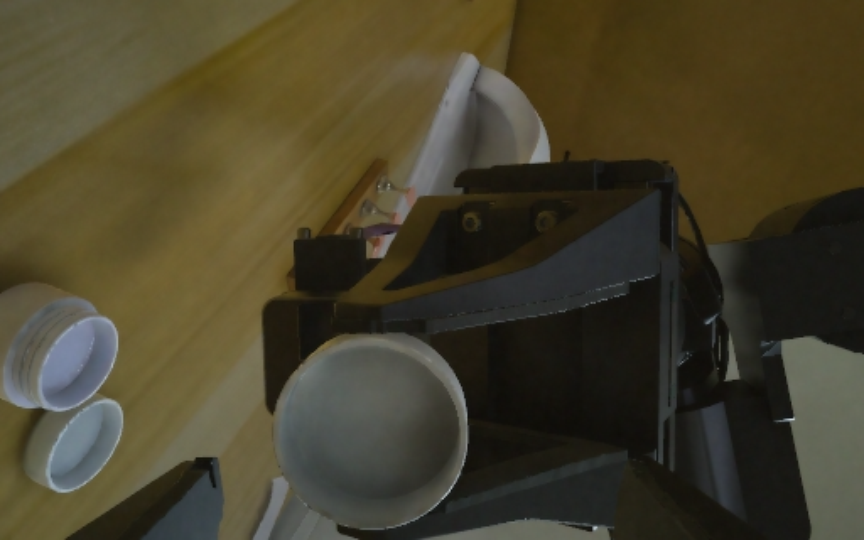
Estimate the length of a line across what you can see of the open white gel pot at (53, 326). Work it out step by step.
True size ≈ 3.5 cm
Edges: (59, 288), (59, 411)
Size in the image = 411 - 288 = 123 px
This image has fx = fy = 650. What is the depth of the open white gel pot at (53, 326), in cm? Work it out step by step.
Distance = focal length × true size / size in the image = 650 × 3.5 / 123 = 18.5 cm
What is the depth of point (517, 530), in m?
0.484
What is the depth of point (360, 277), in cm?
21.4
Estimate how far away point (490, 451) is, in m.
0.172
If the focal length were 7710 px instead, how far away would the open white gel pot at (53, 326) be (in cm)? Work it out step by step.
Distance = focal length × true size / size in the image = 7710 × 3.5 / 123 = 219.4 cm
